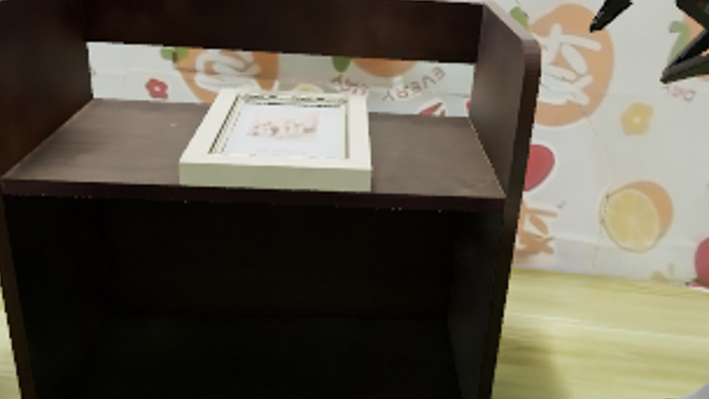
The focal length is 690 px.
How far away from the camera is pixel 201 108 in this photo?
2.280 ft

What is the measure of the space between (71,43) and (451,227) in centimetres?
41.7

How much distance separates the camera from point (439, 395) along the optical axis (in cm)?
69.1

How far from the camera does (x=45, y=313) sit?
0.621 m

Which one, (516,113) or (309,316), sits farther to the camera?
(309,316)

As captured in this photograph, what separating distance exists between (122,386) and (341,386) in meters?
0.211

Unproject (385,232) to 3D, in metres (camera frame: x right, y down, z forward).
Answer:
(0.035, 0.036, 0.757)

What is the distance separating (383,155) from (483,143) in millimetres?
97

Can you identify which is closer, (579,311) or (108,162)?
(108,162)

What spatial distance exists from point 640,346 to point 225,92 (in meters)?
0.552

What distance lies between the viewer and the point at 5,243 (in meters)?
0.550

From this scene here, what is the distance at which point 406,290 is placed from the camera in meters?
0.789

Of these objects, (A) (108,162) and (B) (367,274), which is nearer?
(A) (108,162)

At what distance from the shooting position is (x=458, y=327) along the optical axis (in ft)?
2.388

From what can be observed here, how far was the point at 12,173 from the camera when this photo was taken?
53.5cm

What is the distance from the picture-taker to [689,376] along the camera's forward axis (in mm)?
746

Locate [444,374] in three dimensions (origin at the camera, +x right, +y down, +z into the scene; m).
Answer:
(0.095, 0.182, 0.720)

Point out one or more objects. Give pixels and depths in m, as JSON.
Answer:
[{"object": "dark brown wooden shelf", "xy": [99, 341], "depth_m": 0.754}]
